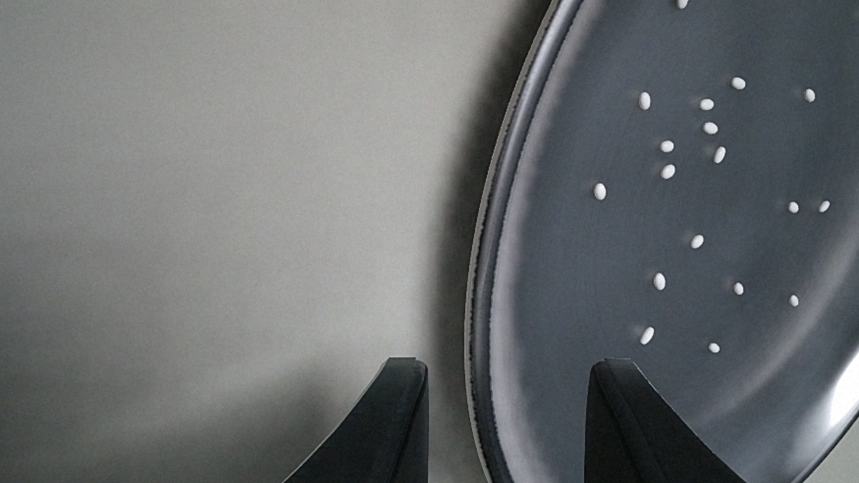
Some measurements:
Shift needed to aim at point (356, 226), excluding any forward motion? In inches, please.
Answer:
left by 1.0 inches / up by 0.8 inches
what depth is point (263, 388) at
In inches, please.
Answer:
5.6 inches
Looking at the wrist feed, should the fingers be moved up or down to point at point (229, 102)?
Answer:
up
For alignment with point (263, 388), what lateral step should the arm take? In inches, please.
Answer:
left by 1.6 inches
